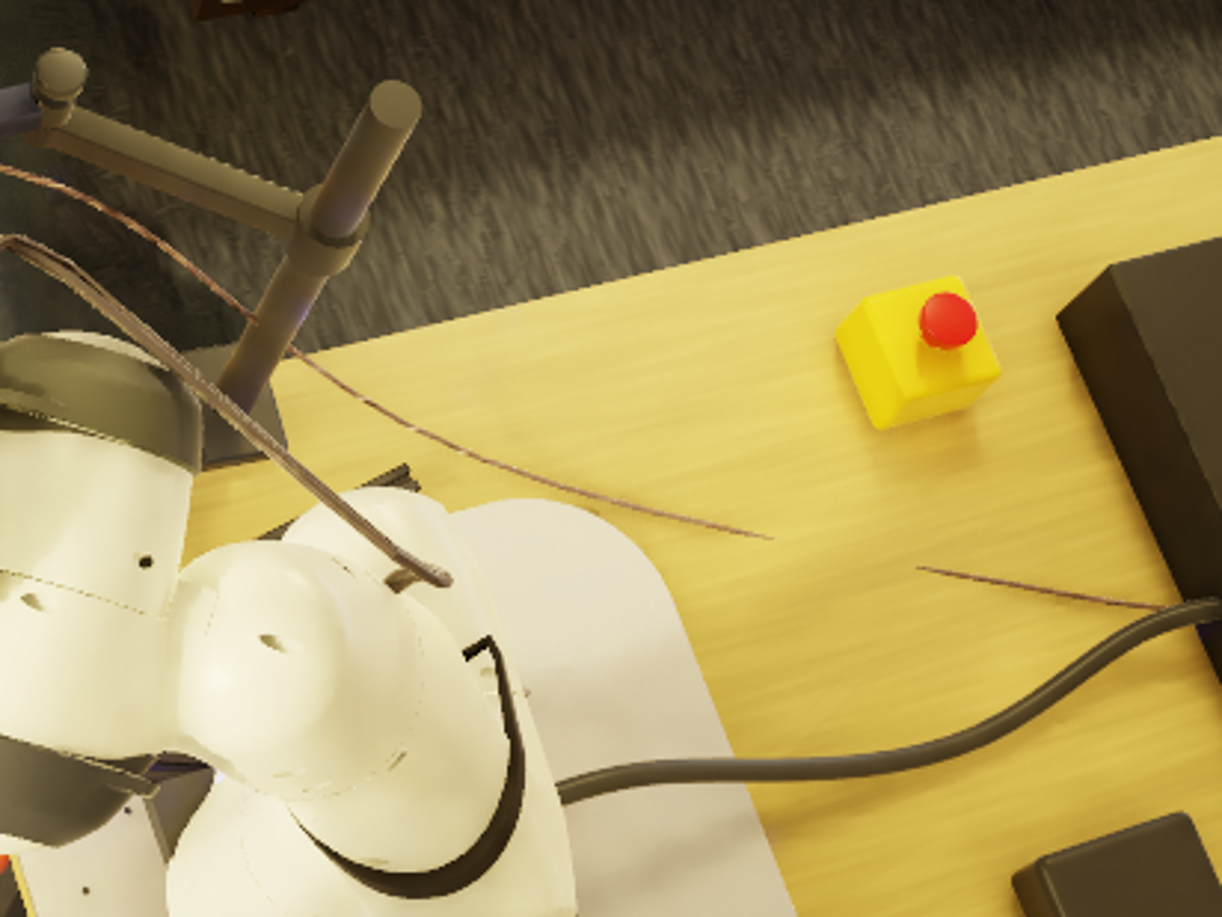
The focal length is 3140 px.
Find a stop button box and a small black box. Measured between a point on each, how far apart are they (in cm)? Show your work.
Stop button box: at (915, 348), depth ≈ 212.8 cm
Small black box: at (1164, 897), depth ≈ 201.3 cm
Offset across the image ≈ 37.7 cm
Depth offset = 212.8 − 201.3 = 11.5 cm
Straight-line distance = √(offset across the image² + depth offset²) = √(37.7² + 11.5²) = 39.4 cm
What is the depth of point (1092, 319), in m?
2.190
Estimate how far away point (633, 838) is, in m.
1.993
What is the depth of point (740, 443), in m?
2.135
